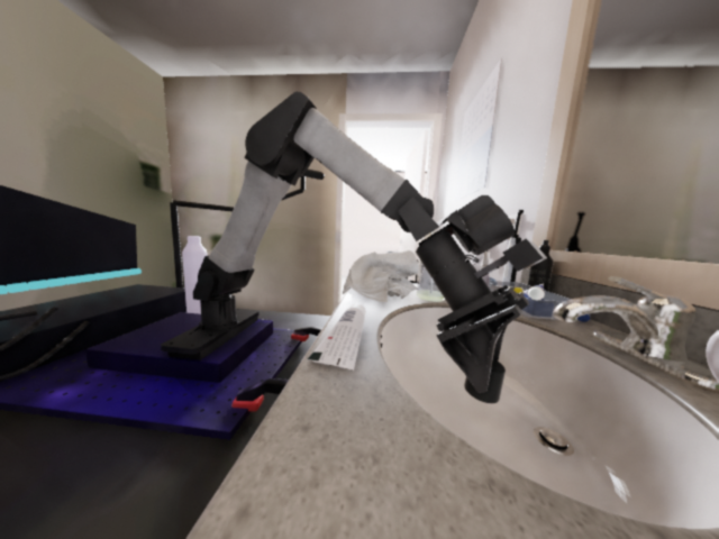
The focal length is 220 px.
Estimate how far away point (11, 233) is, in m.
0.49
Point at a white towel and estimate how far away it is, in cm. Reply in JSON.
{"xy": [370, 280], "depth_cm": 59.3}
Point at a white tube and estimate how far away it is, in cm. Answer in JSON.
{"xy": [346, 345], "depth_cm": 29.4}
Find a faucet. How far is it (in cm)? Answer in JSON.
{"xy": [654, 313], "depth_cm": 30.2}
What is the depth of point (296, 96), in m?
0.32
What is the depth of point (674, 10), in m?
0.39
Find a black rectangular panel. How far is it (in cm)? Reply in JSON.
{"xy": [43, 226], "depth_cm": 53.3}
